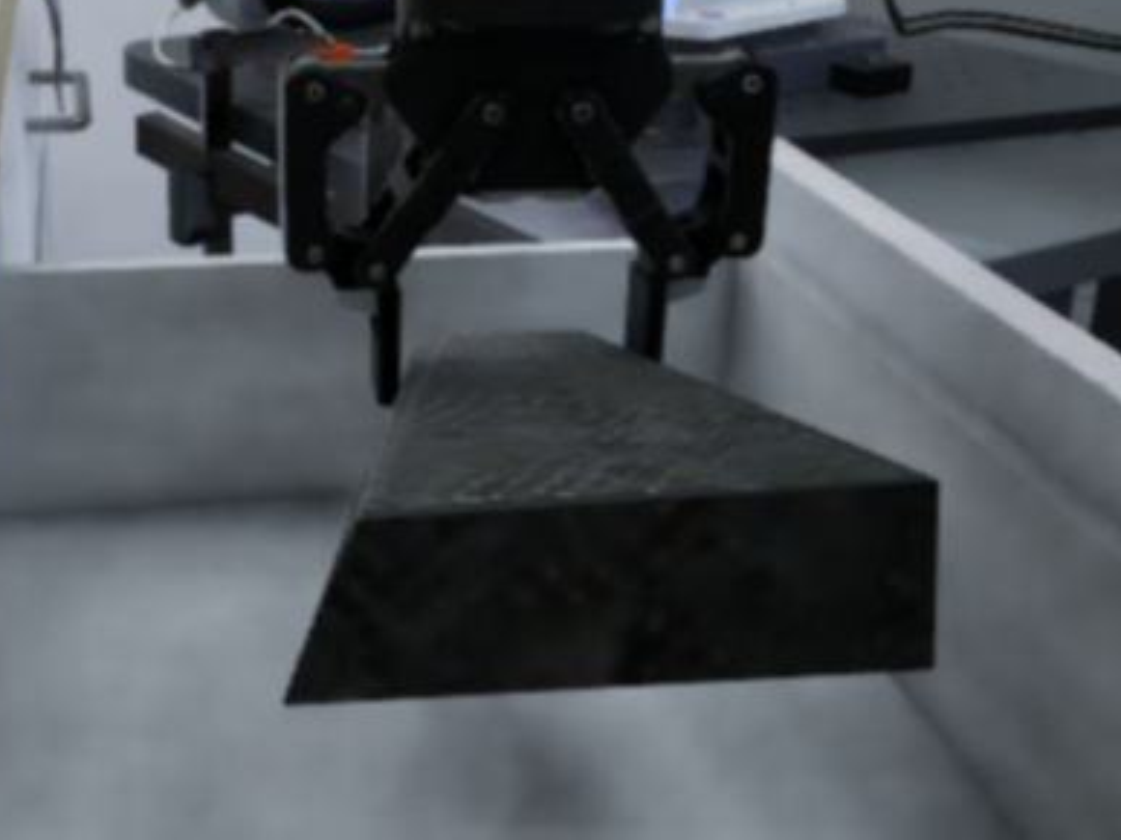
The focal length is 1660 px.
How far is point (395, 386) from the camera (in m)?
0.492
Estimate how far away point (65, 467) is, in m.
0.582
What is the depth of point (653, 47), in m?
0.468
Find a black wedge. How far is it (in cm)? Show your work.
Location: (656, 490)
Endpoints: (351, 520), (938, 487)
Apparent span = √((938 − 351)² + (520 − 487)²) = 588 px
True span ≈ 12.8 cm
Distance from the camera = focal length × true span / apparent span = 1660 × 12.8 / 588 = 36.1 cm
